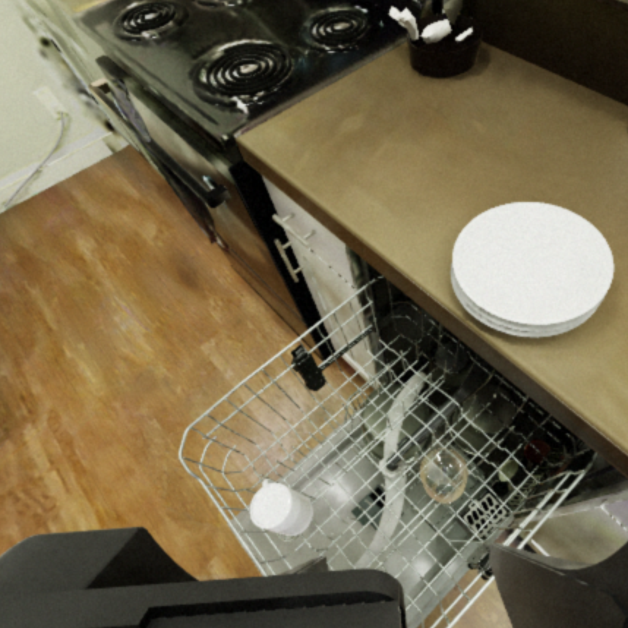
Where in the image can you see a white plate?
(545, 271)

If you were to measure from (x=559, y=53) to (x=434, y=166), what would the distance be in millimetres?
359

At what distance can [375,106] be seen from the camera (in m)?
0.795

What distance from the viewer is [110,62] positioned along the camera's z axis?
4.367ft

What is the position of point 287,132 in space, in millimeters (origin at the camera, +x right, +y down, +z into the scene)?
(-18, -315, 804)

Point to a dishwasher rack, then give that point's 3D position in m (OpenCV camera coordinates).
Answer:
[305,365], at (0.000, 0.120, 0.714)

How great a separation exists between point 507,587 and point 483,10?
1052 millimetres

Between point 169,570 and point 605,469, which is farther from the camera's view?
point 605,469

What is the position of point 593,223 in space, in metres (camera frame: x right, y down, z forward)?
(0.435, -0.133, 0.492)

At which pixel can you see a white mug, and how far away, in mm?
(283,508), 557 mm

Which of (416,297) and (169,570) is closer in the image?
(169,570)

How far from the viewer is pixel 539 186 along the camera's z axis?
56.4cm

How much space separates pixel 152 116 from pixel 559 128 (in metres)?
0.980

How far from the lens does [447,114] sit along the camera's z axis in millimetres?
729

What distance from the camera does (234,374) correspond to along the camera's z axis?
63.92 inches

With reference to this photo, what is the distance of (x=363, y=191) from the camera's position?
65.5 cm

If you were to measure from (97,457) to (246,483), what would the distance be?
649 millimetres

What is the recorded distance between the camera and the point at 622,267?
1.419 feet

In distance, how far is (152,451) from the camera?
59.01 inches

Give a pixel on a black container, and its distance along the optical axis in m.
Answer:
[445, 46], 0.857 m

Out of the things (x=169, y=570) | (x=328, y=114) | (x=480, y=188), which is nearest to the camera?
(x=169, y=570)
